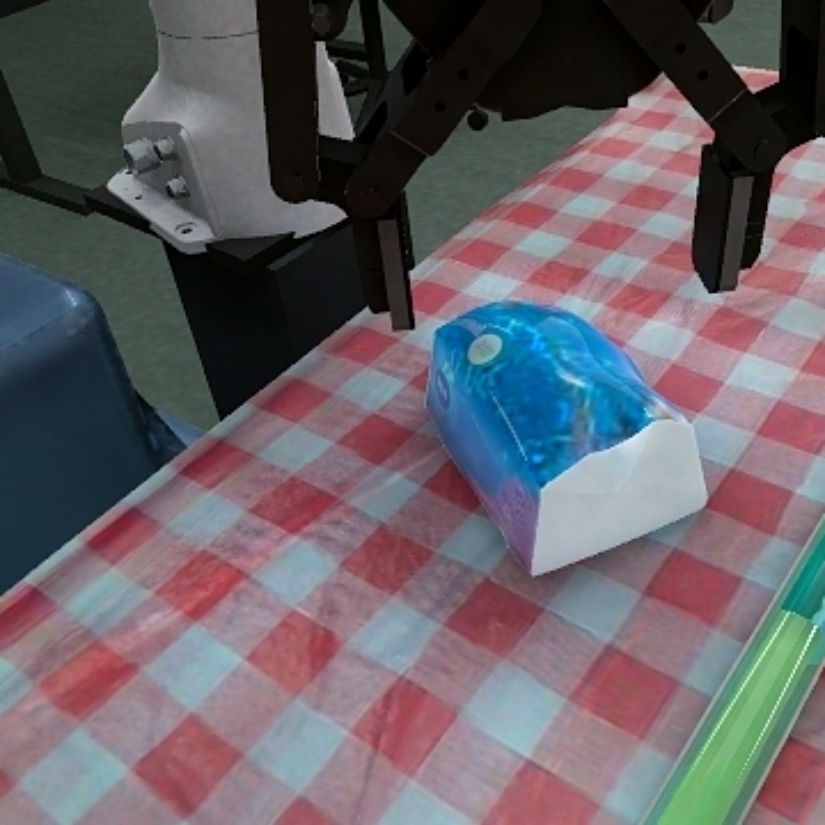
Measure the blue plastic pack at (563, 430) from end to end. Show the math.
Actual span ≈ 13.5 cm
Endpoints: (483, 305), (633, 538)
Apparent span = √((633 − 483)² + (538 − 305)²) = 277 px
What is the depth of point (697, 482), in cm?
42.0
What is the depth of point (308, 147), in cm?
22.2
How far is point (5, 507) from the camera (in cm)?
59.1
